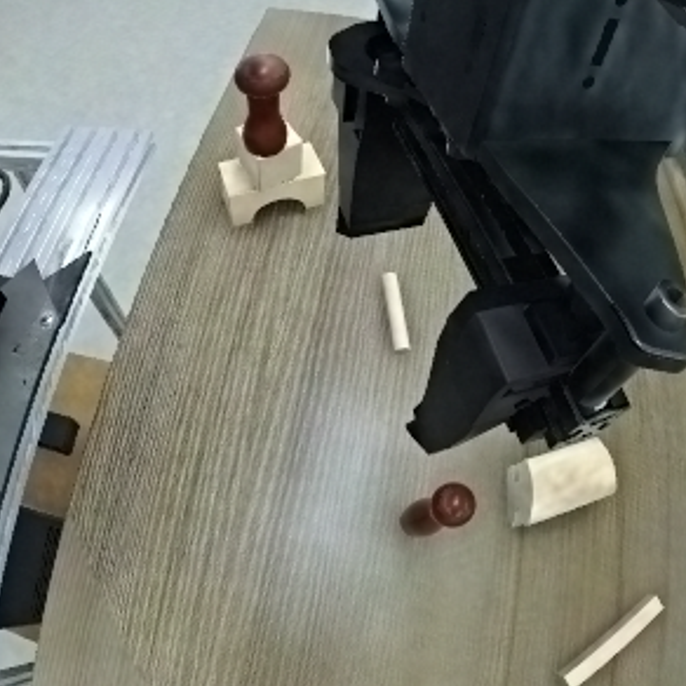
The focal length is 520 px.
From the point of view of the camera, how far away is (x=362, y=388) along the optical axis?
278 millimetres

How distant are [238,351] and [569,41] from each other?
9.74 inches

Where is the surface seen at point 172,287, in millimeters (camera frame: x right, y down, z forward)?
(-100, -32, 294)

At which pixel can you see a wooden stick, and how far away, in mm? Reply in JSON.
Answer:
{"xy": [586, 661], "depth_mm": 213}

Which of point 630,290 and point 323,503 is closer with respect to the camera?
point 630,290

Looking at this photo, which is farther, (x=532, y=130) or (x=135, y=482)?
(x=135, y=482)

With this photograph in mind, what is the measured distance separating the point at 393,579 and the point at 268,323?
0.152m

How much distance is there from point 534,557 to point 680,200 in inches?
12.54

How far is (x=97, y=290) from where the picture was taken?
0.559m

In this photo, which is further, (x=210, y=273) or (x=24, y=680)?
(x=24, y=680)

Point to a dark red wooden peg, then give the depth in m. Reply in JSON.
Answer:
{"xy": [268, 139], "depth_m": 0.254}

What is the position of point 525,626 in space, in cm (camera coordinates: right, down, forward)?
(9.3, 14.5, 22.9)

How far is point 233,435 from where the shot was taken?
0.856 feet

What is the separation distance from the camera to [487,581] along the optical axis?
0.783 ft

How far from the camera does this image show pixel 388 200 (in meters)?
0.128

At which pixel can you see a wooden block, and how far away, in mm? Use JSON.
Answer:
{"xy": [534, 480], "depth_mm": 232}

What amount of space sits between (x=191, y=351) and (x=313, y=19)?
346 millimetres

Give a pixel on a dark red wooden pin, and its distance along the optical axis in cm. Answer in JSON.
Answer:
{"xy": [449, 496], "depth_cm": 18.5}

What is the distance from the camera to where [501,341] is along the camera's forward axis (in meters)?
0.065

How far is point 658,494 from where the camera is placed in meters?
0.262

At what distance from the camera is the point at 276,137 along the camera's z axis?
255 mm
